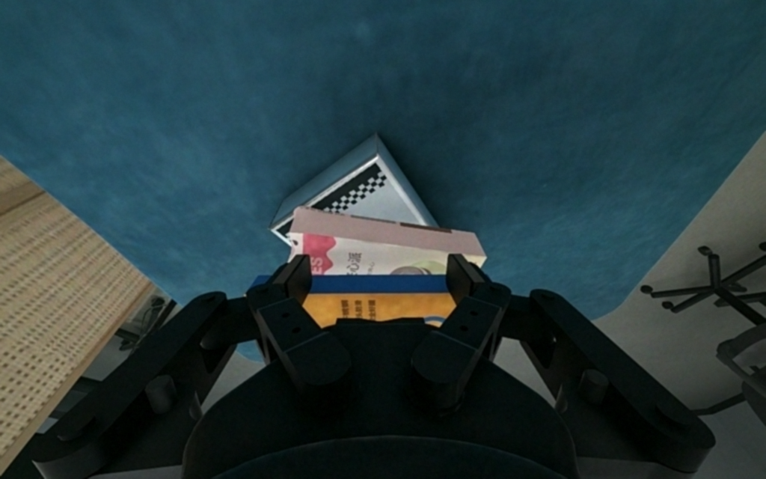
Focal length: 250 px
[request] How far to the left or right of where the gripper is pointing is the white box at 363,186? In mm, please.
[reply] 13 millimetres left
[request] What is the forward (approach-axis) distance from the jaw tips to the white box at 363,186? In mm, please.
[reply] 64 millimetres
